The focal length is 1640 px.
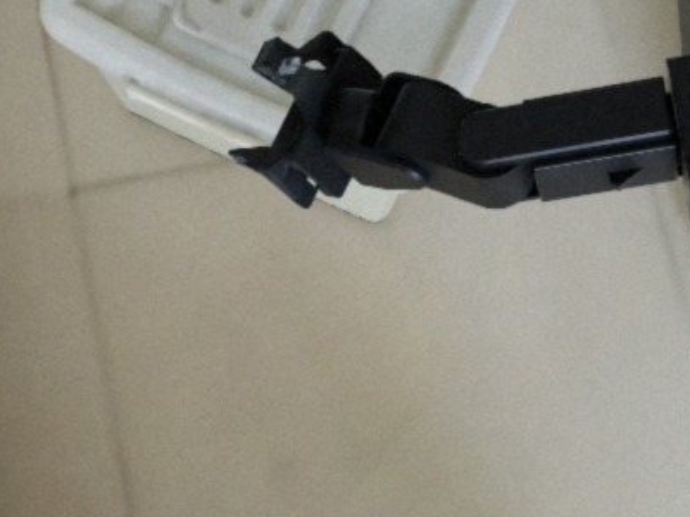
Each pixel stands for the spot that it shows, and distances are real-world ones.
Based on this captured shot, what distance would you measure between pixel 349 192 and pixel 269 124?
0.694ft

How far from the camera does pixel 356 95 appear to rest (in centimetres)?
122.9

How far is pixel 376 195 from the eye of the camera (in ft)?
5.143

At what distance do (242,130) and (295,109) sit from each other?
16.2 cm

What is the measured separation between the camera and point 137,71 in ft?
4.655

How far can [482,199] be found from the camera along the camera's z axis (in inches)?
47.36

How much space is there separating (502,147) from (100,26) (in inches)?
17.31

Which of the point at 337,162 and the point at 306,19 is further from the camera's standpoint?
the point at 306,19

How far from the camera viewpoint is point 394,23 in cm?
145.1

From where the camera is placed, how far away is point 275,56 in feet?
3.929

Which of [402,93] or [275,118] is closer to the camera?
[402,93]

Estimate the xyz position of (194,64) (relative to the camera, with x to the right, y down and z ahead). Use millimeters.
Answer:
(-133, -171, 1435)

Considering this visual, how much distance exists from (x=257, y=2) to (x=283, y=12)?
2.5 centimetres

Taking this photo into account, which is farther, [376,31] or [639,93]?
[376,31]

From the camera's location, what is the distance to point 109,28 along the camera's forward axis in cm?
142.6

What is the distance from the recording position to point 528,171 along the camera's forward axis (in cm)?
119.2

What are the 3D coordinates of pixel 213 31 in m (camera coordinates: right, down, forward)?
(-0.116, -0.200, 1.436)
